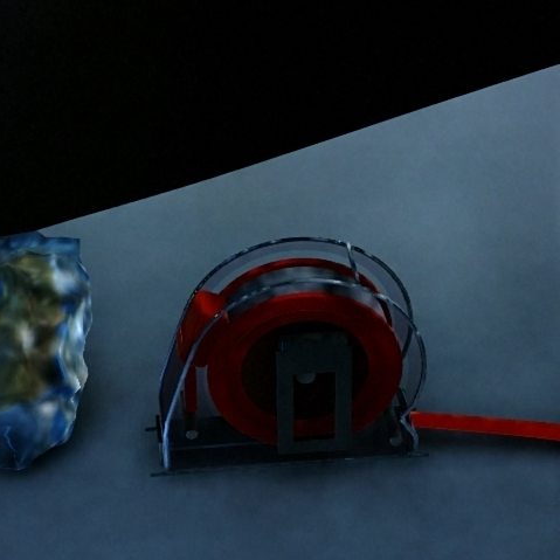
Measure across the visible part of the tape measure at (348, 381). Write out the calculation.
True size ≈ 6.2 cm
Edges: (338, 241), (354, 461)
Size in the image = √((354 - 338)² + (461 - 241)²) = 221 px
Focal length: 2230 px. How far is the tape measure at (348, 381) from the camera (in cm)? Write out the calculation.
Depth = focal length · true size / size in the image = 2230 · 6.2 / 221 = 62.6 cm
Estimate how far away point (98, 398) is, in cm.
66.0
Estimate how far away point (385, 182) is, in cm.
76.6
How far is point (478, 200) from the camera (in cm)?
75.2
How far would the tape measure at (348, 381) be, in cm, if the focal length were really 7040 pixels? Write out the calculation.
Depth = focal length · true size / size in the image = 7040 · 6.2 / 221 = 197.5 cm
